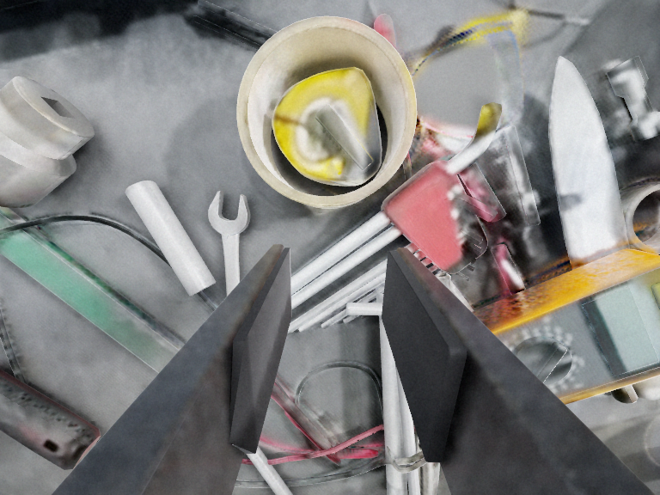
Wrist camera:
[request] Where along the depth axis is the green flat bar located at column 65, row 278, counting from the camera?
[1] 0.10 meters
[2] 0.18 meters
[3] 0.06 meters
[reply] [2]
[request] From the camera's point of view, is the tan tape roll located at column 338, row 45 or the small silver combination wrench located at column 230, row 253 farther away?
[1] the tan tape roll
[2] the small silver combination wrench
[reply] [2]
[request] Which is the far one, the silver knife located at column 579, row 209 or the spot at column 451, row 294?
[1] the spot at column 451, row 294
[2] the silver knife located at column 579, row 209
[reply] [2]
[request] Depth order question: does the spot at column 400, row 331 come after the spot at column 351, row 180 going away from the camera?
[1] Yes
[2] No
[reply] [2]
